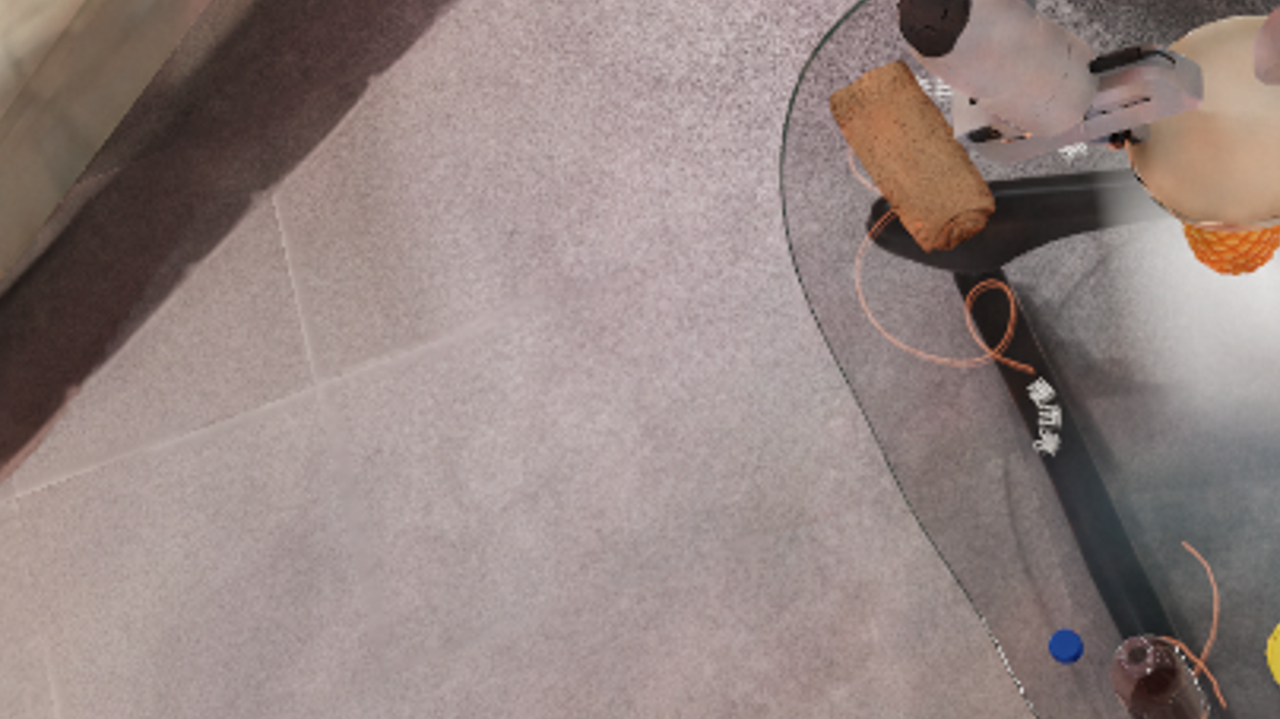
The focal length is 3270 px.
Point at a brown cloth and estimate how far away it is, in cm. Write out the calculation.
Location: (939, 169)
Edges: (863, 76), (965, 240)
Size in pixels = √((965 - 863)² + (240 - 76)²) = 193 px
Physical size ≈ 19.0 cm
Distance = focal length × physical size / size in pixels = 3270 × 19.0 / 193 = 321.9 cm
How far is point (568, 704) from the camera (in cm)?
338.9
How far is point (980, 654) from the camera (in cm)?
332.1
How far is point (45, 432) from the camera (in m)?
3.632
